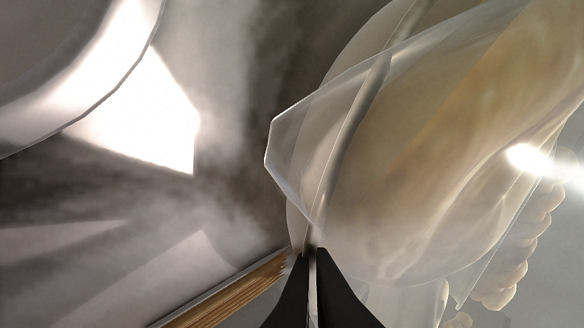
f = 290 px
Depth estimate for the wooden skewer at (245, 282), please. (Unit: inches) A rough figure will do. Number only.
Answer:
6
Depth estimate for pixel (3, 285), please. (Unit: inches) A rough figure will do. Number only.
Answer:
3
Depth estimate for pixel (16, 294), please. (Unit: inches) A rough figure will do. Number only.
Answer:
3
